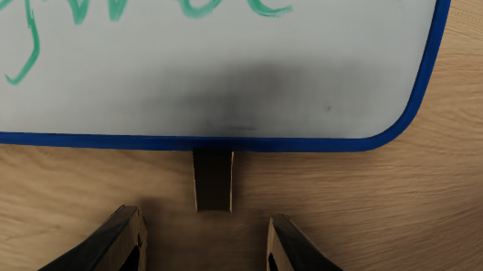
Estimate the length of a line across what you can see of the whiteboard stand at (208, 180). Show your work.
Actual size ≈ 1.2 cm
Opposite edges: (194, 180), (231, 180)
Apparent size = 231 - 194 = 37 px
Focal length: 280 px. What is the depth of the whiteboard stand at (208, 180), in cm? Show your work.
Depth = focal length · actual size / apparent size = 280 · 1.2 / 37 = 9.1 cm
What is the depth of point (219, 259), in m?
0.10
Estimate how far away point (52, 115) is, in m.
0.09
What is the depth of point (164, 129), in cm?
9.1
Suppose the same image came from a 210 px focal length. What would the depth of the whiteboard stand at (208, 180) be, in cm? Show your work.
Depth = focal length · actual size / apparent size = 210 · 1.2 / 37 = 6.8 cm
